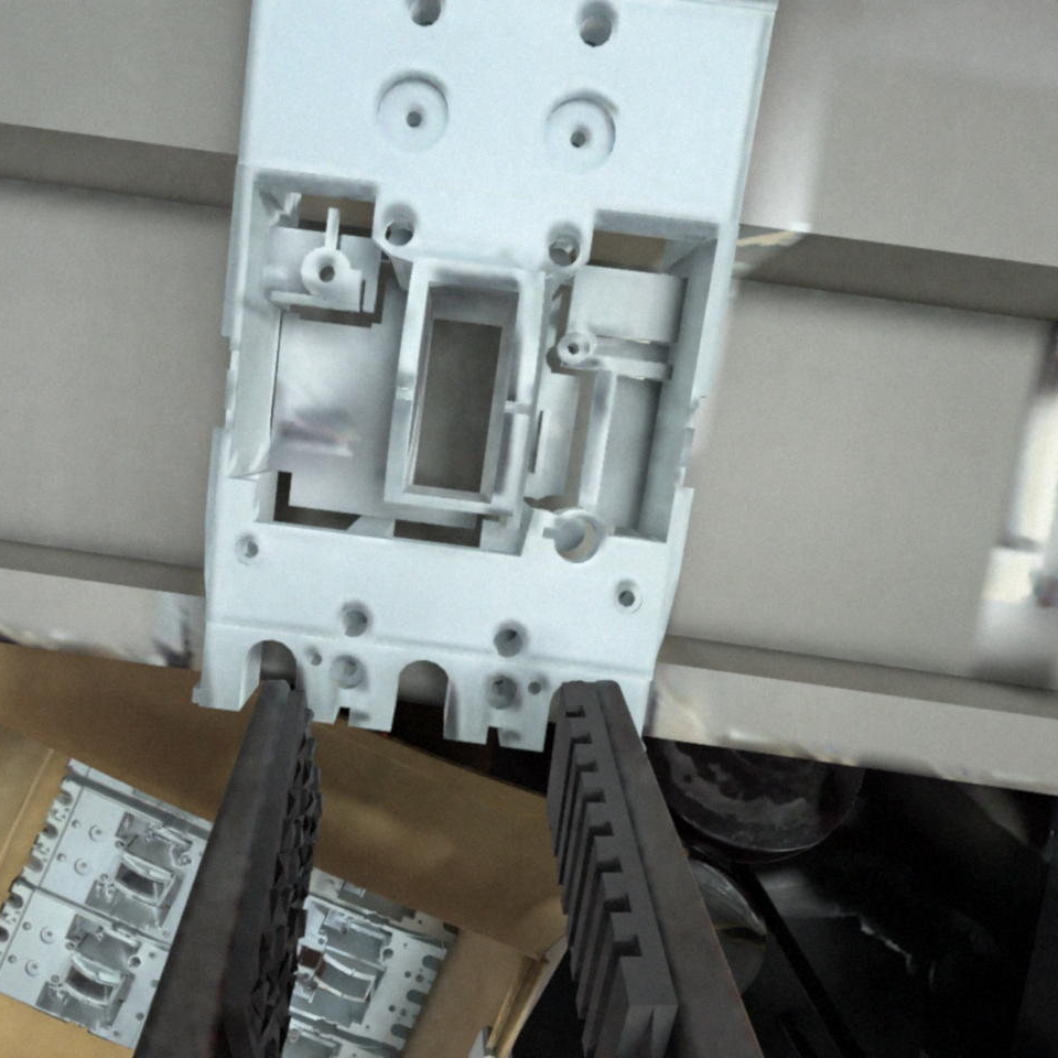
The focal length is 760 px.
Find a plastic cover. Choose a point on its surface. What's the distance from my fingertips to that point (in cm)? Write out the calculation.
Where the fingertips would meet: at (439, 748), depth ≈ 10.2 cm
Plastic cover: at (657, 141), depth ≈ 11.1 cm
Forward = object depth − fingertip depth = 11.1 − 10.2 = 0.9 cm
Right of the fingertips ≈ 3.2 cm
Down from the fingertips ≈ -8.6 cm
Distance = √(forward² + right² + down²) = √(0.9² + 3.2² + (-8.6)²) = 9.2 cm
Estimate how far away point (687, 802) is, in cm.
87.1
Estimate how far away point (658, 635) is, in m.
0.12
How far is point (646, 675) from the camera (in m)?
0.12
